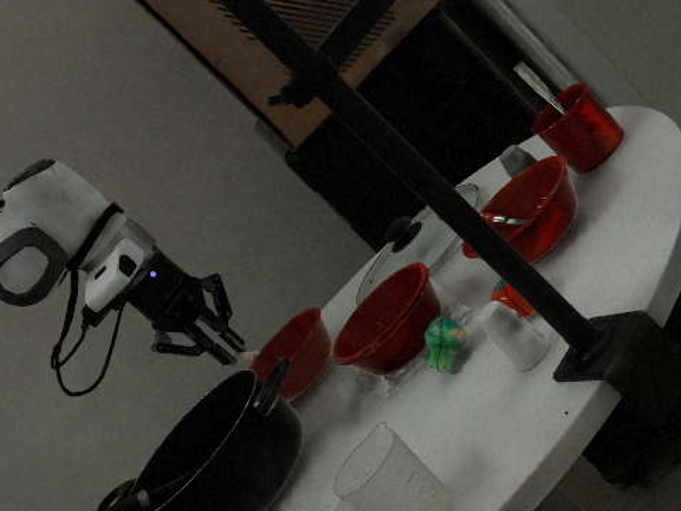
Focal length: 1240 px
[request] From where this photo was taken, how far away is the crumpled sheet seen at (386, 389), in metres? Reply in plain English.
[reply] It's 1.48 m away.
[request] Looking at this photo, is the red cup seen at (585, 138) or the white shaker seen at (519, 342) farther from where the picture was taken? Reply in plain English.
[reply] The red cup, it's more distant.
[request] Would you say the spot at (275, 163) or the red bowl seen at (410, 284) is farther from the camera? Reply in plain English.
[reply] I'd go with the spot at (275, 163).
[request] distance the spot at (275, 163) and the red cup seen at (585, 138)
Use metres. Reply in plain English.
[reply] About 1.29 m, straight-line.
